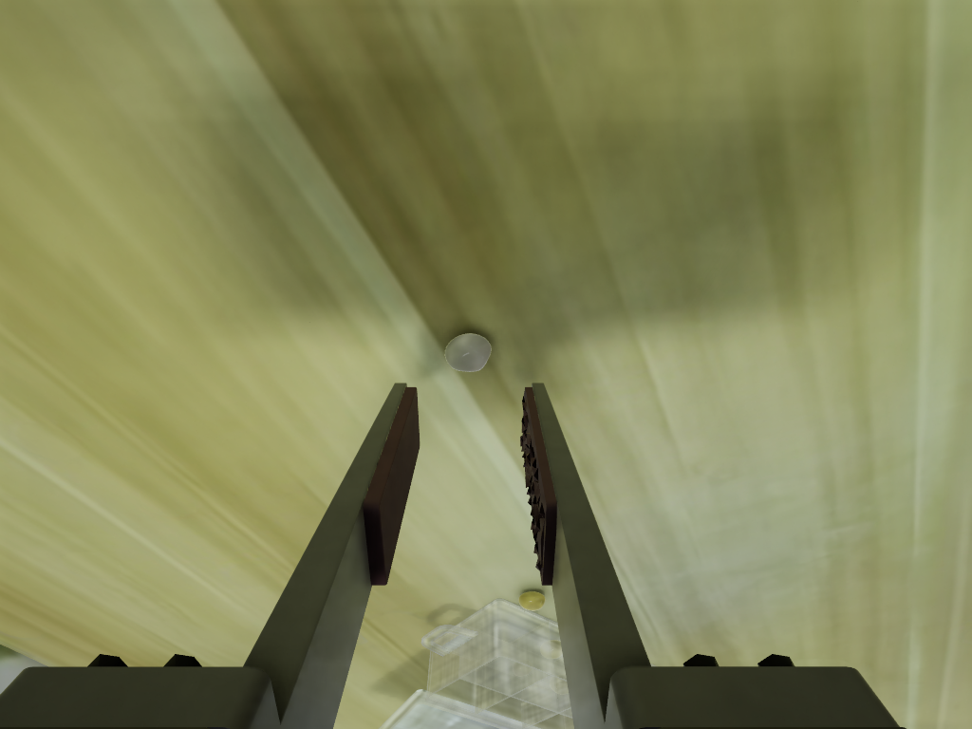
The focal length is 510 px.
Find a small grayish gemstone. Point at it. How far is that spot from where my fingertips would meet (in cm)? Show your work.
Where the fingertips would meet: pixel (469, 416), depth ≈ 14.5 cm
Small grayish gemstone: pixel (465, 346), depth ≈ 15.8 cm
Forward = object depth − fingertip depth = 15.8 − 14.5 = 1.3 cm
Right of the fingertips ≈ -0.2 cm
Down from the fingertips ≈ -2.0 cm
Distance = √(forward² + right² + down²) = √(1.3² + (-0.2)² + (-2.0)²) = 2.4 cm
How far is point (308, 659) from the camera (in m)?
0.06
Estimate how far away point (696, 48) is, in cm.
11.8
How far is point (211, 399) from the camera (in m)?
0.18
